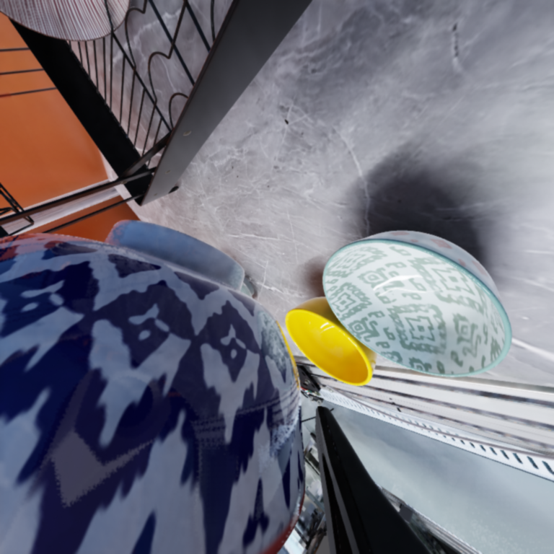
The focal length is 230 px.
Tell me how far into the scene the light green patterned bowl at (424,311) sits, measured from the camera. 0.192 meters
The spot at pixel (96,37): more than 0.11 meters from the lens or not? yes
What's the depth to the black dish rack at (249,19)? 0.108 meters
Give the 3D distance separating the yellow bowl at (338,345) and the light green patterned bowl at (424,311). 0.132 meters
Report the depth value at the spot at pixel (190,199). 0.404 meters
